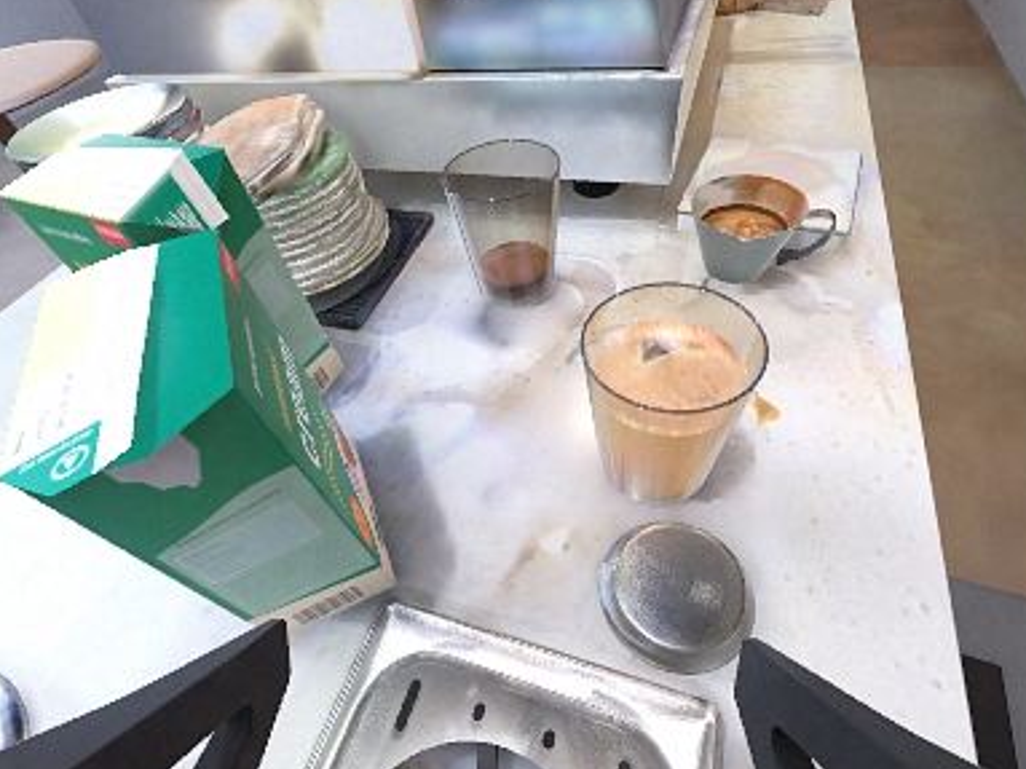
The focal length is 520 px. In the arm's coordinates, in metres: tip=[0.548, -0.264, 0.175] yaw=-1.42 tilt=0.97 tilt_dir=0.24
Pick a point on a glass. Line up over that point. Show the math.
Glass: at (499, 213)
Spot straight below the gripper: (554, 742)
Gap right in the image ≈ -0.023 m
Gap up in the image ≈ 0.260 m
Image right, in the arm's axes = (cos(yaw), sin(yaw)) = (cos(-1.42), sin(-1.42)) = (0.150, -0.989)
Image up, in the arm's axes = (-sin(yaw), cos(yaw)) = (0.989, 0.150)
Move = gap right × image right + gap up × image up = -0.023 × (0.150, -0.989) + 0.260 × (0.989, 0.150) = (0.254, 0.062) m
Goal = tip + move = (0.548, -0.264) + (0.254, 0.062) = (0.802, -0.202) m
Distance to move = √(0.254² + 0.062²) = 0.261 m
Lined up before moving (within 0.02 m)? 0.261 ≥ 0.02, so no
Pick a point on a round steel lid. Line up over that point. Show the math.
Round steel lid: at (708, 609)
Spot straight below the gripper: (554, 742)
Gap right in the image ≈ 0.069 m
Gap up in the image ≈ 0.049 m
Image right, in the arm's axes = (cos(yaw), sin(yaw)) = (cos(-1.42), sin(-1.42)) = (0.150, -0.989)
Image up, in the arm's axes = (-sin(yaw), cos(yaw)) = (0.989, 0.150)
Move = gap right × image right + gap up × image up = 0.069 × (0.150, -0.989) + 0.049 × (0.989, 0.150) = (0.059, -0.061) m
Goal = tip + move = (0.548, -0.264) + (0.059, -0.061) = (0.607, -0.325) m
Distance to move = √(0.059² + (-0.061)²) = 0.085 m
Lined up before moving (within 0.02 m)? 0.085 ≥ 0.02, so no
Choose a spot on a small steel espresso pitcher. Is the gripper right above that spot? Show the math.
Small steel espresso pitcher: at (740, 229)
Spot straight below the gripper: (554, 742)
Gap right in the image ≈ 0.139 m
Gap up in the image ≈ 0.301 m
Image right, in the arm's axes = (cos(yaw), sin(yaw)) = (cos(-1.42), sin(-1.42)) = (0.150, -0.989)
Image up, in the arm's axes = (-sin(yaw), cos(yaw)) = (0.989, 0.150)
Move = gap right × image right + gap up × image up = 0.139 × (0.150, -0.989) + 0.301 × (0.989, 0.150) = (0.319, -0.092) m
Goal = tip + move = (0.548, -0.264) + (0.319, -0.092) = (0.867, -0.356) m
Distance to move = √(0.319² + (-0.092)²) = 0.332 m
Lined up (within 0.02 m)? 0.332 ≥ 0.02, so no
